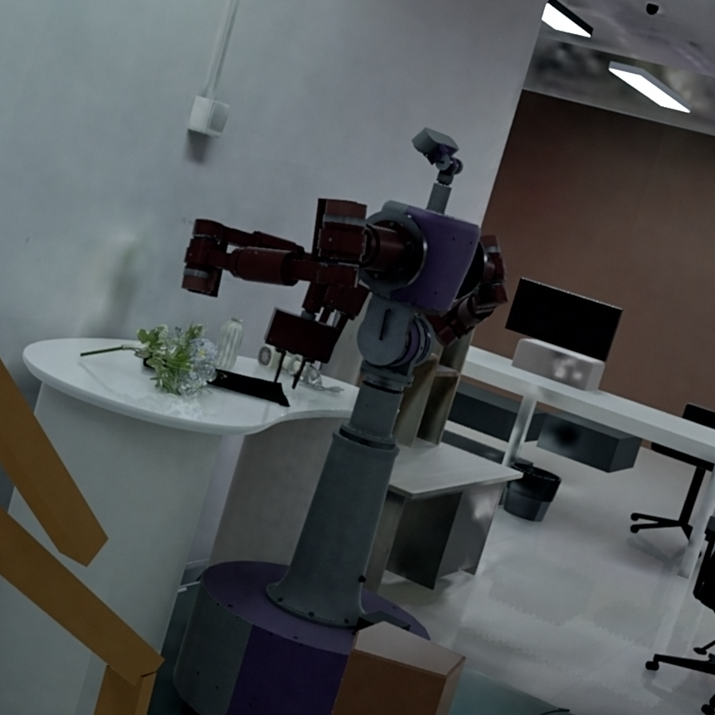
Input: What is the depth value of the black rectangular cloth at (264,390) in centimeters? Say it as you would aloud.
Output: Three hundred thirty-one centimetres
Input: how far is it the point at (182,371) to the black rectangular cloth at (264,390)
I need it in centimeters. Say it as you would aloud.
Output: Thirty-eight centimetres
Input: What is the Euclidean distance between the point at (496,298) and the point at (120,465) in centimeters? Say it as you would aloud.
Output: One hundred nine centimetres
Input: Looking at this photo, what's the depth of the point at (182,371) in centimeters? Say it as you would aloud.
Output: Two hundred ninety-seven centimetres
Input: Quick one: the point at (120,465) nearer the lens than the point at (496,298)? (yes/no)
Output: Yes
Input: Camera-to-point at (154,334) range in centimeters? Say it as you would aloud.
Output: Three hundred two centimetres
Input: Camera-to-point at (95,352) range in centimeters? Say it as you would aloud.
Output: Three hundred five centimetres
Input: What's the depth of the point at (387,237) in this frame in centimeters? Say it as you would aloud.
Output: Two hundred ninety-three centimetres
